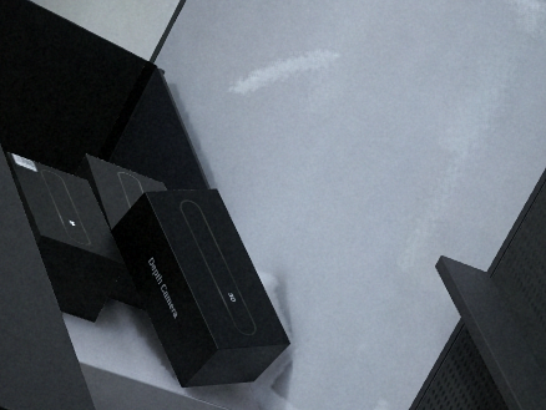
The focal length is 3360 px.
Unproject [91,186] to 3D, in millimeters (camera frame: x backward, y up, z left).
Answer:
(-3721, 21, 201)

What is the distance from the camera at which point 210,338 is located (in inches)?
136.90

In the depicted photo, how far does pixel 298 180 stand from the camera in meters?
3.70

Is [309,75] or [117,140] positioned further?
[117,140]

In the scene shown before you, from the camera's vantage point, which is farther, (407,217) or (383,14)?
(383,14)

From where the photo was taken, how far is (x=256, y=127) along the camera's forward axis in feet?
12.73

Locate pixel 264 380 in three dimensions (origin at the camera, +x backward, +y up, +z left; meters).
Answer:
(-3.581, -0.187, 0.009)

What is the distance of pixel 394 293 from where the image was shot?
10.994 feet

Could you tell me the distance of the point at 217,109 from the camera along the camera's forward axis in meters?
4.02

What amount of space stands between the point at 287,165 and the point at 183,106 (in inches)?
16.48

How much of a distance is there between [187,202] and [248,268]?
0.316 ft

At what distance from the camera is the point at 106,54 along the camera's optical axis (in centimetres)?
418.4

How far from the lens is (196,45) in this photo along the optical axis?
164.44 inches

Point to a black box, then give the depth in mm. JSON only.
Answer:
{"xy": [206, 273], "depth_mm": 3527}

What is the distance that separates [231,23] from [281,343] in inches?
26.52

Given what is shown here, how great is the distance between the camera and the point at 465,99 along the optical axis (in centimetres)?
336.2

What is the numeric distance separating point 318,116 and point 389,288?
15.58 inches

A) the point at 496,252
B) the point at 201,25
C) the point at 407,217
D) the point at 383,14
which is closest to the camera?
the point at 496,252
